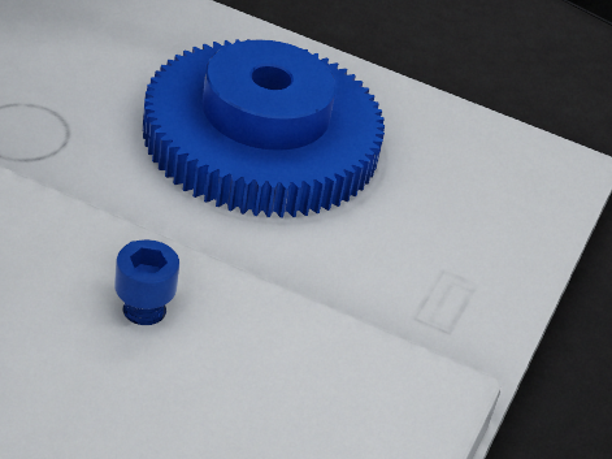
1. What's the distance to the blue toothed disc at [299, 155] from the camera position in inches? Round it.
Around 14 in
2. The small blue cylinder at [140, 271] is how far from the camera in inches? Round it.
Around 11 in
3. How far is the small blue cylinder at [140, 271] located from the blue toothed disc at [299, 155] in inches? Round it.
Around 3 in
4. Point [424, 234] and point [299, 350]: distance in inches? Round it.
Around 3 in
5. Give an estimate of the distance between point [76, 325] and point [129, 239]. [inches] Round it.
Around 1 in
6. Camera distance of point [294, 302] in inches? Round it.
Around 12 in
